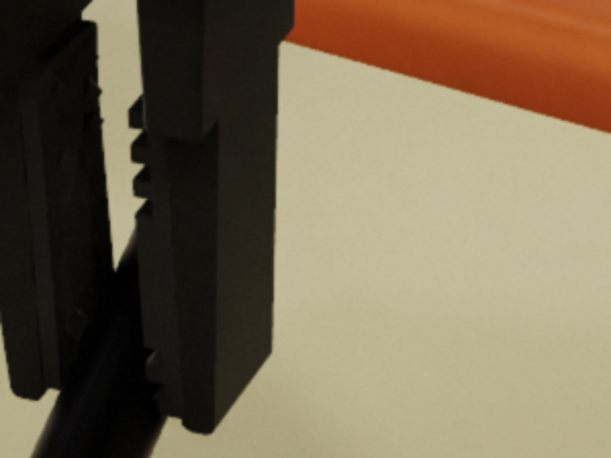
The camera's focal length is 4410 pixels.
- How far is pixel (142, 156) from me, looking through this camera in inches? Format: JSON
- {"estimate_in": 17.3}
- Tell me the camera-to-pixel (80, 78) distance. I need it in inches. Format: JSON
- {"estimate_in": 17.7}
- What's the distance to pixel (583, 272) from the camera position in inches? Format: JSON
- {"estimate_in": 27.6}
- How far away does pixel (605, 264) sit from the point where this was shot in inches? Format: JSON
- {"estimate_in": 27.8}
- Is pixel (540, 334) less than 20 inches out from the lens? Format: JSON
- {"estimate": false}
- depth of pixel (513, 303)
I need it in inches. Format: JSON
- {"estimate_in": 27.3}
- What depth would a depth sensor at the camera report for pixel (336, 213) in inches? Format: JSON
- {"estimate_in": 28.7}
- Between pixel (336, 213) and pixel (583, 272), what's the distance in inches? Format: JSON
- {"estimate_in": 1.9}
